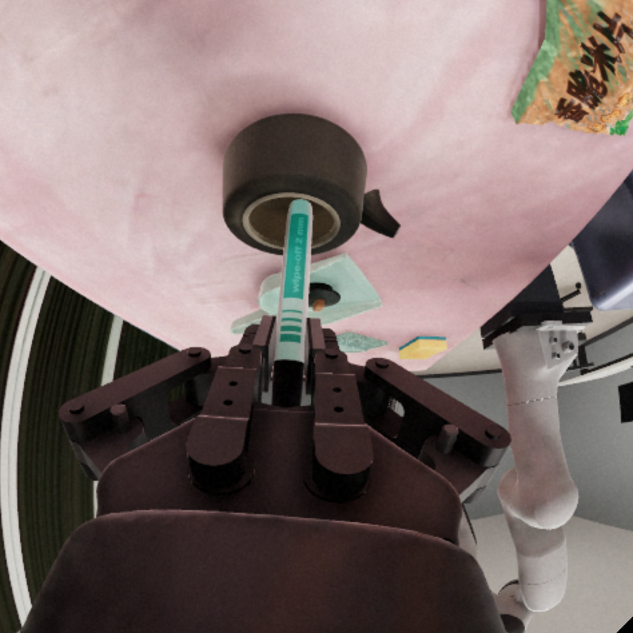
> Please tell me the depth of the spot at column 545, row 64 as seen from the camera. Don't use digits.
ninety-eight millimetres
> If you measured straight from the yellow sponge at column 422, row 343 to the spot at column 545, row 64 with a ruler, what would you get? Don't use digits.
five hundred forty-four millimetres
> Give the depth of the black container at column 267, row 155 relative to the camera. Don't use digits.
one hundred forty-nine millimetres
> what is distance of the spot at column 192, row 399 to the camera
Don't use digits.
one hundred eight millimetres
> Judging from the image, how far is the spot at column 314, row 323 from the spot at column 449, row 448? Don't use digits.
eighty-six millimetres
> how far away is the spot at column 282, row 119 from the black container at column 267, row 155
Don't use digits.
twenty-seven millimetres
